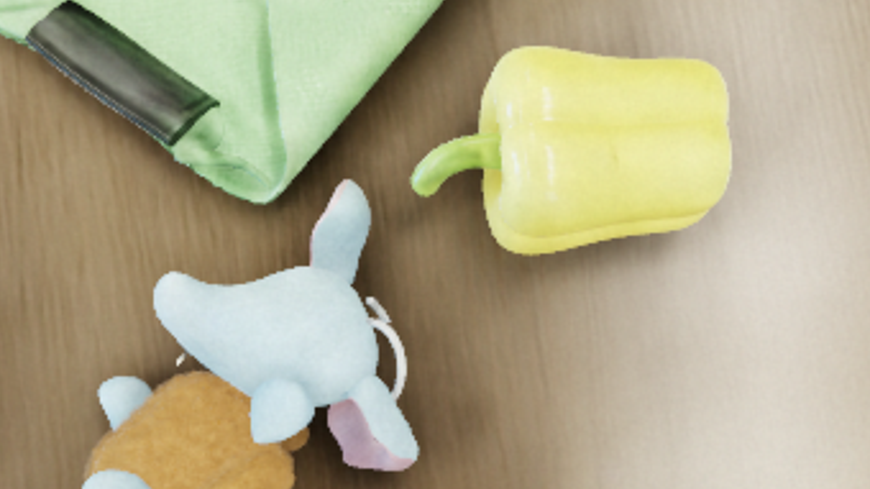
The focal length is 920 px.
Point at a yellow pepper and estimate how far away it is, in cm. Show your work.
Position in the image: (646, 167)
Opposite edges: (435, 149), (731, 149)
Apparent size = 731 - 435 = 296 px
True size: about 6.8 cm
Distance from the camera = focal length * true size / apparent size = 920 * 6.8 / 296 = 21.1 cm
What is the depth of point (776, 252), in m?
0.244
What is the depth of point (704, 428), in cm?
24.0
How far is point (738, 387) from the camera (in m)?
0.241
